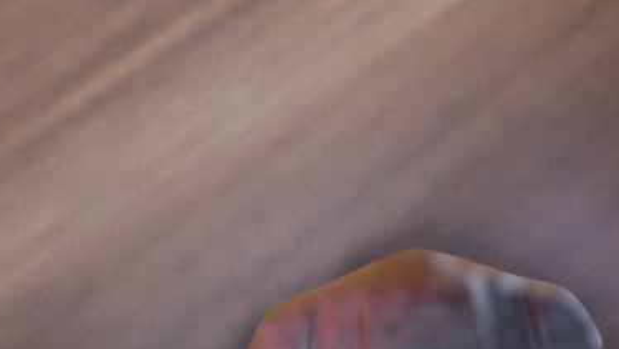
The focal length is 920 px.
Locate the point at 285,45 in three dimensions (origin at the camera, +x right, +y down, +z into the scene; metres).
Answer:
(-0.003, -0.015, 0.108)

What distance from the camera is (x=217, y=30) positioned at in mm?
109

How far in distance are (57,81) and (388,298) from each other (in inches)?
2.12

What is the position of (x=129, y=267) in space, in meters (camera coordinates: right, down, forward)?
(-0.020, 0.010, 0.106)

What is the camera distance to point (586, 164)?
0.337 ft

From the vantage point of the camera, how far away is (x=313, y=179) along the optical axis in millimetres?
105

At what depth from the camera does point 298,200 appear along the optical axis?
105 millimetres

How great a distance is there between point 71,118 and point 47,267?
0.017 meters

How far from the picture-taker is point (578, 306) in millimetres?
76

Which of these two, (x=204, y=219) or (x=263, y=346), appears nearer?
(x=263, y=346)

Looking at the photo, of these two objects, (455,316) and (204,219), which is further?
(204,219)

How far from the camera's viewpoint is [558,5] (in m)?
0.106

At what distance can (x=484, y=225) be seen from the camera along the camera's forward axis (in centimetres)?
10.3

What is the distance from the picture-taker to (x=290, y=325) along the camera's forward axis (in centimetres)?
7.7

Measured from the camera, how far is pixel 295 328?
0.252 feet

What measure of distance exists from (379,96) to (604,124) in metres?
0.026

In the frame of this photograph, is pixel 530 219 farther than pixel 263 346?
Yes

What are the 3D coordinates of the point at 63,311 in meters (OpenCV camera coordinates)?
(-0.028, 0.015, 0.105)

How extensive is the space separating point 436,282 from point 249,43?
44 mm

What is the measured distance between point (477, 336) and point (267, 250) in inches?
1.43
